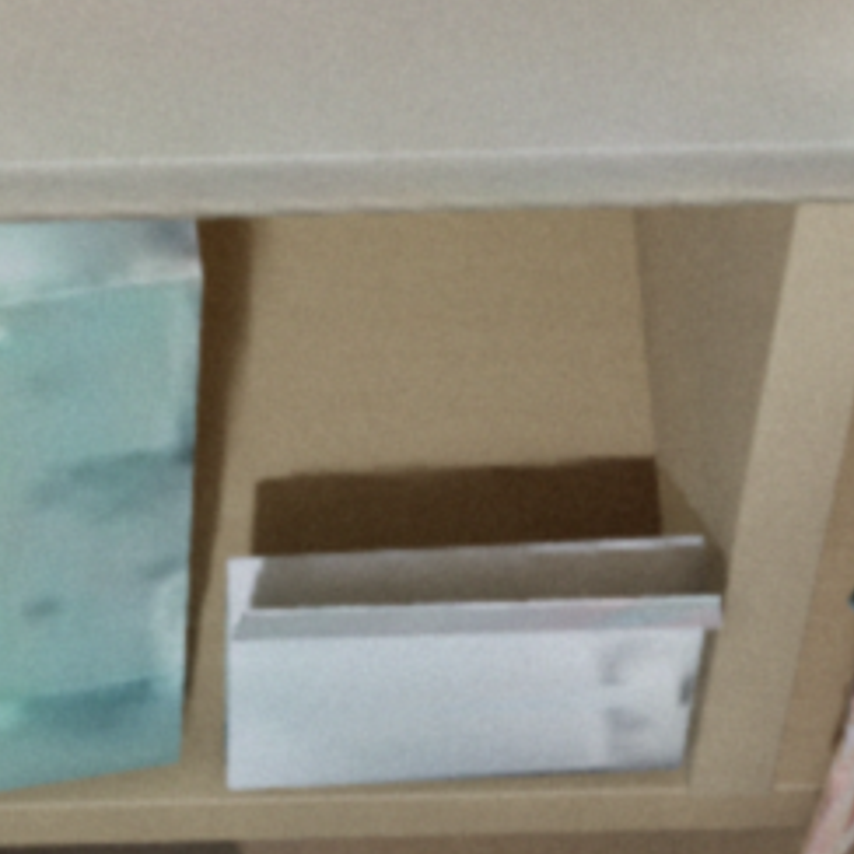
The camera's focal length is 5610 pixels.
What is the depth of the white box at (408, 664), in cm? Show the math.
Physical span ~ 10.1 cm
Opposite edges: (224, 673), (699, 652)
Span in pixels = sqrt((699 - 224)**2 + (673 - 652)**2) = 475 px
Depth = focal length * physical span / span in pixels = 5610 * 10.1 / 475 = 119.3 cm
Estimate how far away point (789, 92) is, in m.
1.01
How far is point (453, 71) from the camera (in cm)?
101.5
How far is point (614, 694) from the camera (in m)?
1.21
